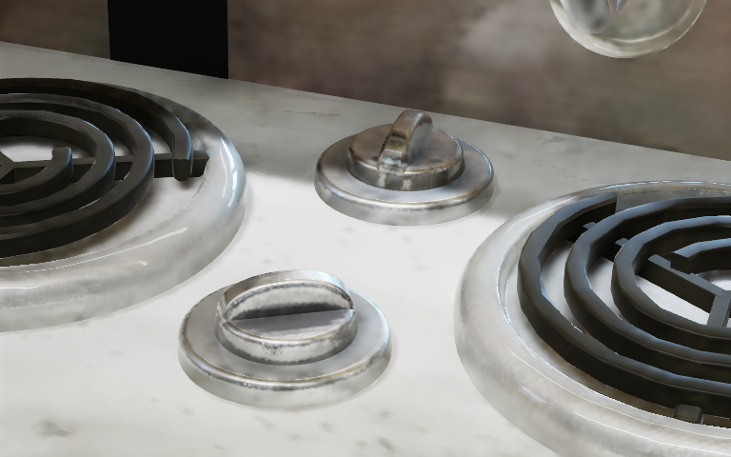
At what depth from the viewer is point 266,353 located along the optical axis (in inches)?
14.65

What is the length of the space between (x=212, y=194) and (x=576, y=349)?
0.400 feet

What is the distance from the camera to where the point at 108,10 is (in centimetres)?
53.9

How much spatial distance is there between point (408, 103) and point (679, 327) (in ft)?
0.561

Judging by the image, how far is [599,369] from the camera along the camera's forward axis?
0.359 meters

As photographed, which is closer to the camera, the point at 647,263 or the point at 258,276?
the point at 258,276

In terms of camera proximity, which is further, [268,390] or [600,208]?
[600,208]

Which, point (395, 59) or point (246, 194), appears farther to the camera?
point (395, 59)

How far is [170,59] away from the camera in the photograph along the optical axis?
53.9 centimetres

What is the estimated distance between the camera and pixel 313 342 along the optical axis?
0.373 m

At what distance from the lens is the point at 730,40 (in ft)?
1.543

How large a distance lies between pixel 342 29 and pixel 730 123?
128 millimetres

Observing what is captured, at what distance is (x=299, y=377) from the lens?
36.9cm

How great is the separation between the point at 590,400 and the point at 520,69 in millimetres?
171

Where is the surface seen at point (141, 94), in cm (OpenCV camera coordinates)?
(-7.0, -4.2, 49.1)

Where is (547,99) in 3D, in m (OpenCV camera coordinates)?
(0.058, -0.041, 0.499)

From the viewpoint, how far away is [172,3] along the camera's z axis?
20.82 inches
